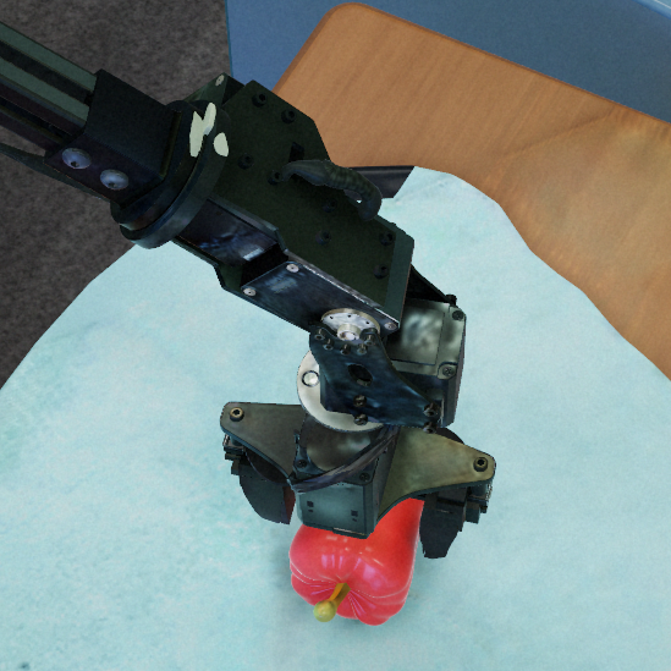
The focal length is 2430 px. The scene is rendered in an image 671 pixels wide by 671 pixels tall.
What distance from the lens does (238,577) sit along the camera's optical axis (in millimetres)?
949

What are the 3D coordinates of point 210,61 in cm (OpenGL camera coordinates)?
(-10.1, 22.1, -195.9)

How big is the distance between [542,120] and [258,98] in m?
0.335

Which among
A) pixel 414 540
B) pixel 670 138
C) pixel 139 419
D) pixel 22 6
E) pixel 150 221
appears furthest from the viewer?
pixel 22 6

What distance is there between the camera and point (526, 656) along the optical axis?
0.932 meters

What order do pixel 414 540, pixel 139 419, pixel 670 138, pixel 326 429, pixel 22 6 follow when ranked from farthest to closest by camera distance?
pixel 22 6
pixel 670 138
pixel 139 419
pixel 414 540
pixel 326 429

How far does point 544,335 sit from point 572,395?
3.0 cm

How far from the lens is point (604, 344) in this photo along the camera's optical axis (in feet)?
3.290

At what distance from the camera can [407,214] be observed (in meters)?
1.037

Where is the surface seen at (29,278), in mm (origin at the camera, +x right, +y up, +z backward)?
(-233, 44, -1855)

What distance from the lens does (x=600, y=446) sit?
0.978 meters

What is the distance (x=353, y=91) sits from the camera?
107.6 cm

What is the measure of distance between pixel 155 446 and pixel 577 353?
0.177 m

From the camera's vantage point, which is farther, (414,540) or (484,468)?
(414,540)

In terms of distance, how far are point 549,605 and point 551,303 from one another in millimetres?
138

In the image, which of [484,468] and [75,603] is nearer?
[484,468]

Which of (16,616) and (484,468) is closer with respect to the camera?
(484,468)

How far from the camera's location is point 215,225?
74.6 cm

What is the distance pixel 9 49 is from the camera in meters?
0.710

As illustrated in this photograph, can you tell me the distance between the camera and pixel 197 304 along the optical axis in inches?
40.01

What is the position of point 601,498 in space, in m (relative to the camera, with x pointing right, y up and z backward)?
(0.106, -0.065, -0.966)

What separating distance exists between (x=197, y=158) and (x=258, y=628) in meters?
0.267

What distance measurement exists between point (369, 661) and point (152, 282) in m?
0.195
